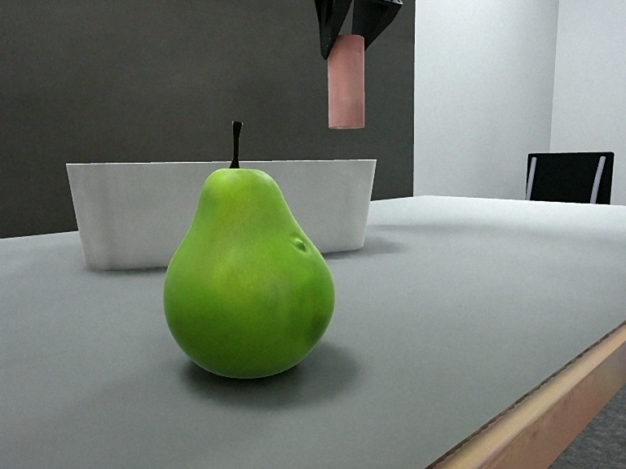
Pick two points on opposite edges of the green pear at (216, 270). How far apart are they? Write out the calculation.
True size ≈ 6.2 cm
Opposite edges: (163, 303), (297, 223)
Apparent size = √((297 - 163)² + (303 - 223)²) = 156 px
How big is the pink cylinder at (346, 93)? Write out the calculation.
True size ≈ 10.7 cm
Opposite edges: (346, 34), (346, 128)
Apparent size = 128 - 34 = 94 px
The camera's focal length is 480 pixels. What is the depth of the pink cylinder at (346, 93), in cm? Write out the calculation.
Distance from the camera = focal length × true size / apparent size = 480 × 10.7 / 94 = 54.6 cm
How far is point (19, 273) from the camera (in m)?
0.387
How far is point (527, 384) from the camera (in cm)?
18.6
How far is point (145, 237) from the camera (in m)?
0.387
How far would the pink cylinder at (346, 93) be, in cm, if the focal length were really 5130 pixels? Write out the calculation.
Distance from the camera = focal length × true size / apparent size = 5130 × 10.7 / 94 = 583.9 cm
